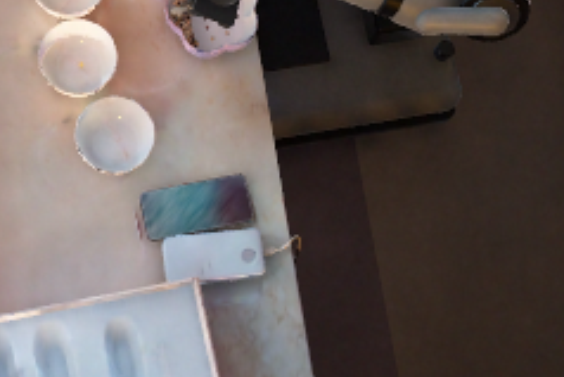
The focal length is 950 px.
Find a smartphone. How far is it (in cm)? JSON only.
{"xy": [228, 209], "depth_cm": 143.2}
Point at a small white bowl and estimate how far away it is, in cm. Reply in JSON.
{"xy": [60, 62], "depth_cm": 146.9}
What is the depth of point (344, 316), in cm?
216.8
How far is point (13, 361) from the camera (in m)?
1.319
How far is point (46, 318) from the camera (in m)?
1.326
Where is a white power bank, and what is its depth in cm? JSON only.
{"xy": [207, 264], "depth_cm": 139.4}
